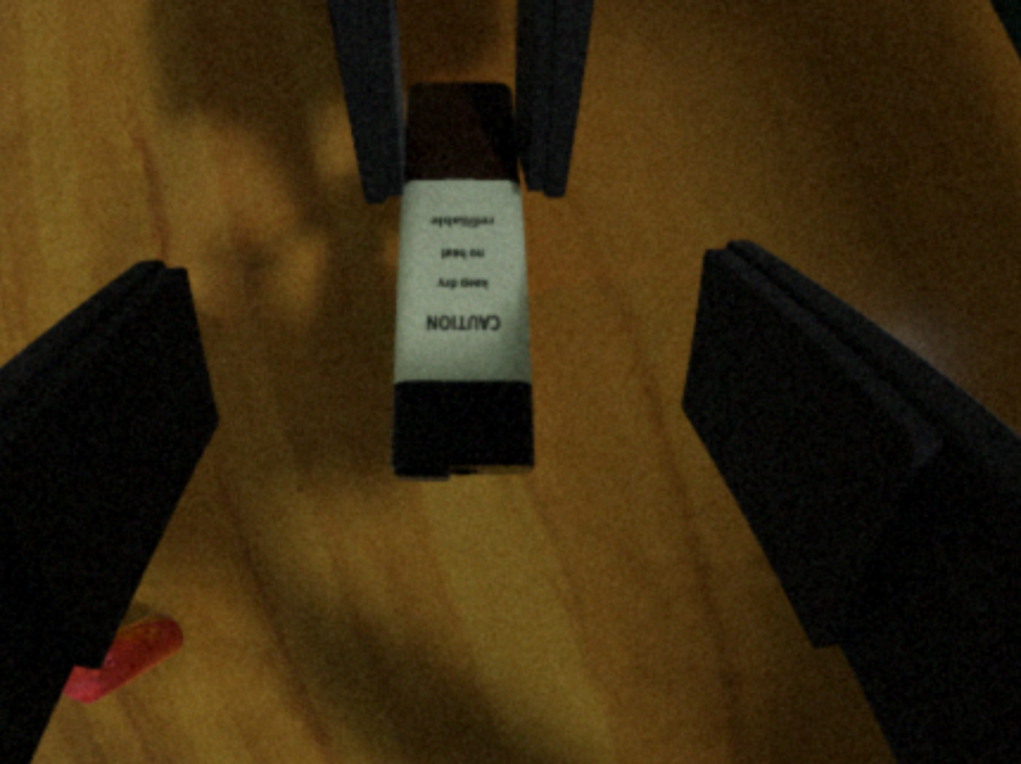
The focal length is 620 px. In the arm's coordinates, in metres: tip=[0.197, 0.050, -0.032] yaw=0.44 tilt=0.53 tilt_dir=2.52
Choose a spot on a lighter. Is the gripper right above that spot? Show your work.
Lighter: at (464, 176)
Going straight down, the gripper lands at: (501, 337)
Gap right in the image ≈ -0.008 m
Gap up in the image ≈ 0.032 m
Image right, in the arm's axes = (cos(yaw), sin(yaw)) = (cos(0.44), sin(0.44)) = (0.905, 0.426)
Image up, in the arm's axes = (-sin(yaw), cos(yaw)) = (-0.426, 0.905)
Move = gap right × image right + gap up × image up = -0.008 × (0.905, 0.426) + 0.032 × (-0.426, 0.905) = (-0.021, 0.026) m
New position = tip + move = (0.197, 0.050) + (-0.021, 0.026) = (0.176, 0.076) m
Length of the move = √((-0.021)² + 0.026²) = 0.033 m
Lined up (within 0.02 m)? 0.033 ≥ 0.02, so no
